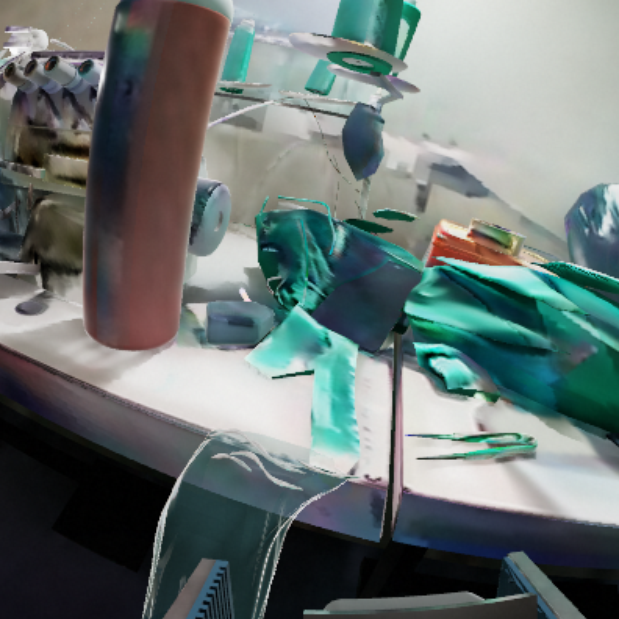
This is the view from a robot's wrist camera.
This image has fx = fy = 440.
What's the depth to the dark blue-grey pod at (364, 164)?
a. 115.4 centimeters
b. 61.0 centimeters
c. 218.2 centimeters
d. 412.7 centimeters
b

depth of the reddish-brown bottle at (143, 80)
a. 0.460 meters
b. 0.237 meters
b

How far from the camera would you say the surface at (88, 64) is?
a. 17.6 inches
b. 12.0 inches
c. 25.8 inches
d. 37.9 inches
b

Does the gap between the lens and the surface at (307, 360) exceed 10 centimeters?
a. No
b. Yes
b

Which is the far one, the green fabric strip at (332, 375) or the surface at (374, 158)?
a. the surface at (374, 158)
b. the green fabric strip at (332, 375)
a

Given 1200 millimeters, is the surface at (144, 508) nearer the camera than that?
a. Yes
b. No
a

